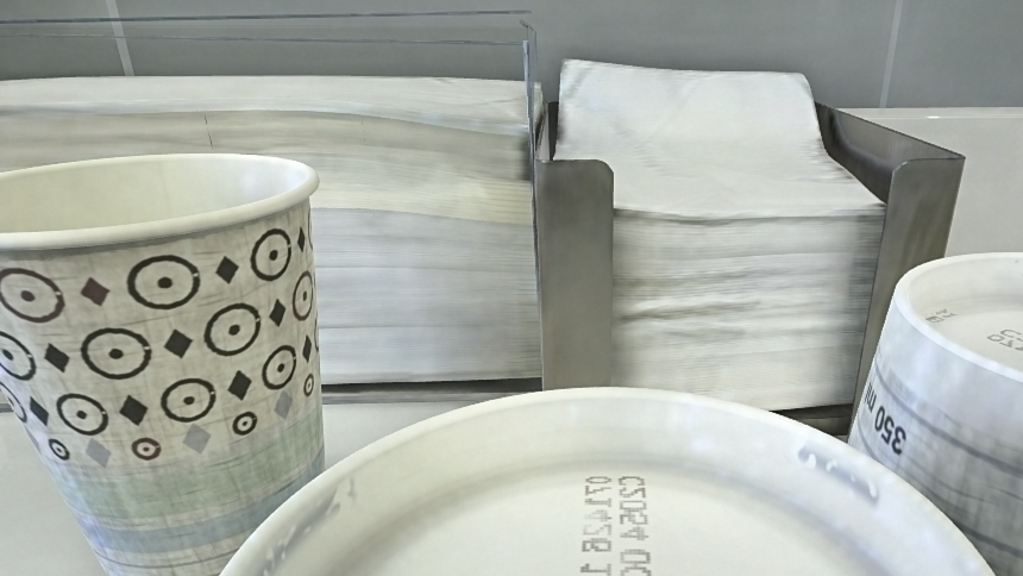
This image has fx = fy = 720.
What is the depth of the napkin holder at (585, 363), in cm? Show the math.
Real size ≈ 2.5 cm
Edges: (537, 246), (612, 243)
Size in the image = √((612 − 537)² + (246 − 243)²) = 75 px
Depth = focal length × real size ÷ size in the image = 720 × 2.5 ÷ 75 = 24.0 cm
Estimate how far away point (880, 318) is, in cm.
25.4
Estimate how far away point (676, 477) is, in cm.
8.2
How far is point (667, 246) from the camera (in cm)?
25.7
